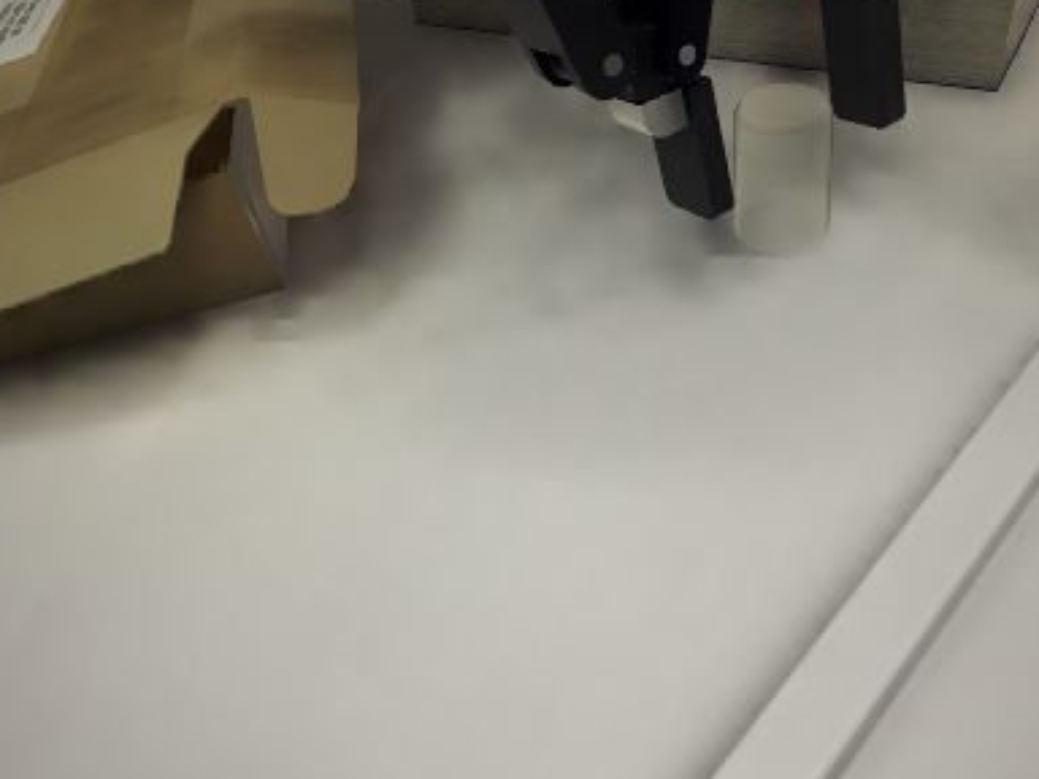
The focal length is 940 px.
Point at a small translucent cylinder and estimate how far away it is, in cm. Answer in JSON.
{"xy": [794, 185], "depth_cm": 24.8}
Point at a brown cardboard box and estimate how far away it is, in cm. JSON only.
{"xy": [215, 14], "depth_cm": 29.1}
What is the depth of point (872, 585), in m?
0.17
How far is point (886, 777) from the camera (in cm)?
15.3
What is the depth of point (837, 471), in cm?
20.9
